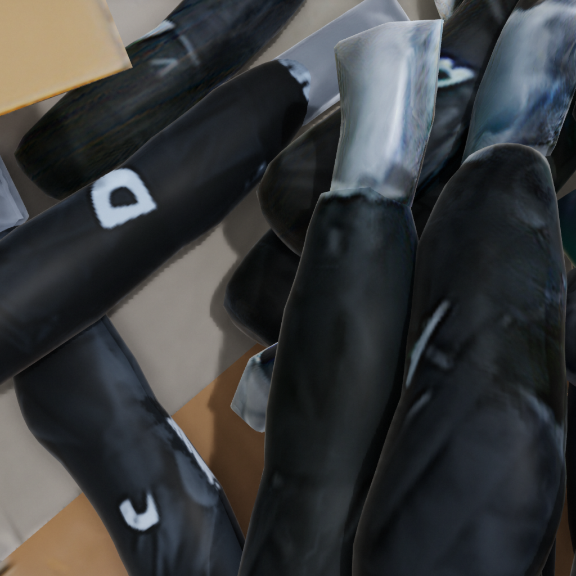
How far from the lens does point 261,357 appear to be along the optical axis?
0.281 meters

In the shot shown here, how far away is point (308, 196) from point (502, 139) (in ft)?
0.267

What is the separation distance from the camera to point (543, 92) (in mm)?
244

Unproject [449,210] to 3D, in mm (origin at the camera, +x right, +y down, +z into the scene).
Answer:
(58, -28, 221)

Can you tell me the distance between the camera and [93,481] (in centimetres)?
28.9

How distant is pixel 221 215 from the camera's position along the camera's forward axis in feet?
0.998

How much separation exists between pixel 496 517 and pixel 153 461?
0.530 feet

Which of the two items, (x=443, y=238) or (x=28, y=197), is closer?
(x=443, y=238)

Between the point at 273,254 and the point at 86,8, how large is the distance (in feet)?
0.501

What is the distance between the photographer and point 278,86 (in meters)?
0.317

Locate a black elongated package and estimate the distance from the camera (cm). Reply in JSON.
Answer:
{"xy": [457, 461], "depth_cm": 17.8}

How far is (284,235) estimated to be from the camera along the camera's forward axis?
287 millimetres

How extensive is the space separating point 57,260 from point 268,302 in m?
0.096

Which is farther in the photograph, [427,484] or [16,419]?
[16,419]

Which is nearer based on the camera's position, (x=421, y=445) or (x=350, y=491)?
(x=421, y=445)

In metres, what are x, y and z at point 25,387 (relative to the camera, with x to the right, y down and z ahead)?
(-0.129, 0.049, 0.303)

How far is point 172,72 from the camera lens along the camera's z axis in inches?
12.96

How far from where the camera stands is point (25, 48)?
0.549 feet
